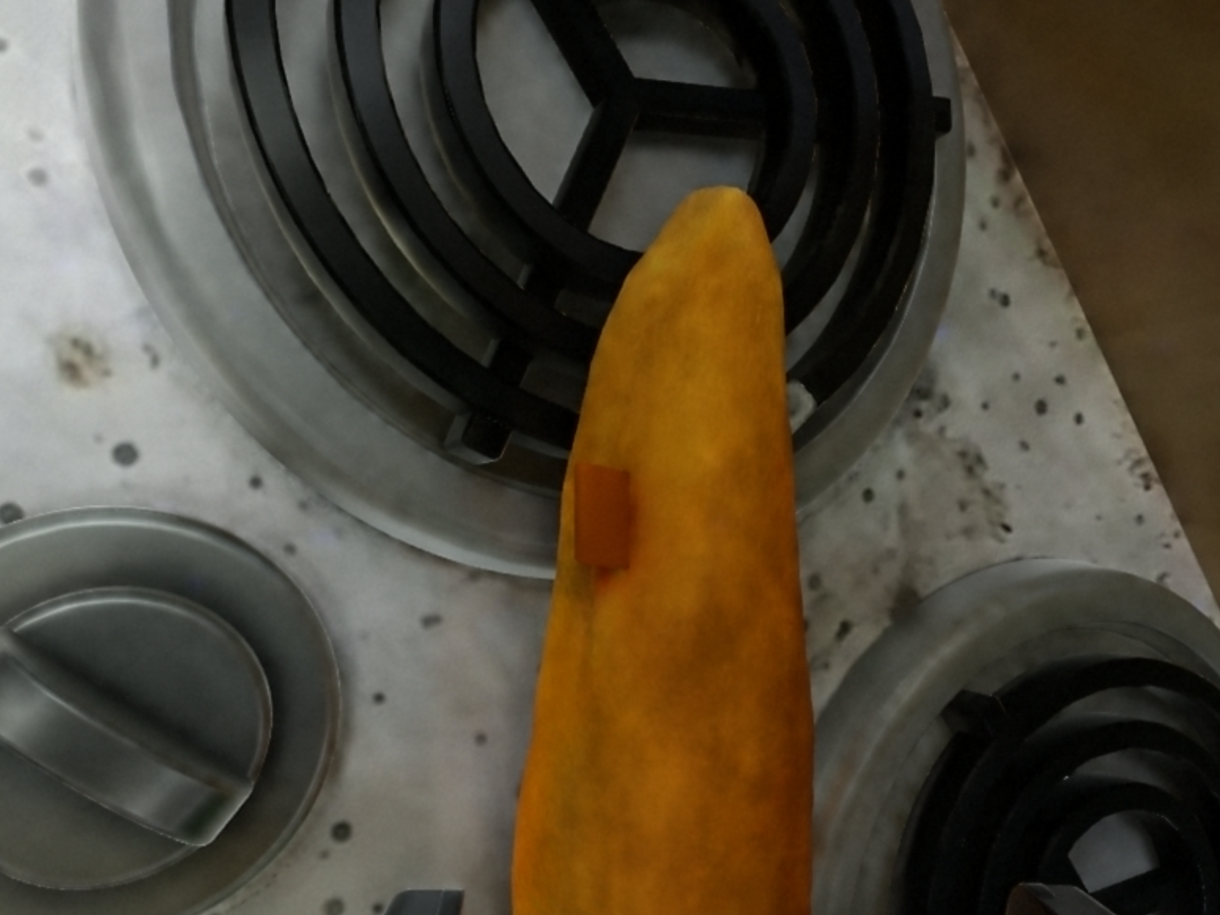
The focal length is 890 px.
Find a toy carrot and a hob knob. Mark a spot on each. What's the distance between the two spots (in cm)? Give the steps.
Toy carrot: pixel (710, 597), depth ≈ 9.3 cm
Hob knob: pixel (155, 681), depth ≈ 10.2 cm
Gap across the image ≈ 6.4 cm
Depth gap = 10.2 - 9.3 = 0.9 cm
Total distance = √(gap across the image² + depth gap²) = √(6.4² + 0.9²) = 6.5 cm
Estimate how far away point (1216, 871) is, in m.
0.170
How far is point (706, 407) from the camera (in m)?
0.093
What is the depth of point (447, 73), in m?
0.106
